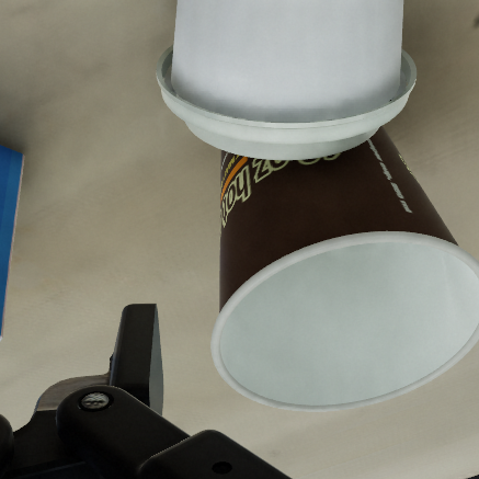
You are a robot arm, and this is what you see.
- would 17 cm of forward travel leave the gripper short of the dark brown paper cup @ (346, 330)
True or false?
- false
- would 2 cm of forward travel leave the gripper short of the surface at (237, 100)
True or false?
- true
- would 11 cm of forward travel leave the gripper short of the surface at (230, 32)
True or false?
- false
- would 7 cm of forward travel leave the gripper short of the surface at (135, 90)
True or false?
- true
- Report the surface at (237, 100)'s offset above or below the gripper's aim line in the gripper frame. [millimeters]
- Move 40 mm up.
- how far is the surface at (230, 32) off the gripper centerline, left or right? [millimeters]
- Close to 27 mm left.
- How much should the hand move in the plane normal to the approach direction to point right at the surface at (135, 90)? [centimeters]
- Shift 6.1 cm left and 3.1 cm up.
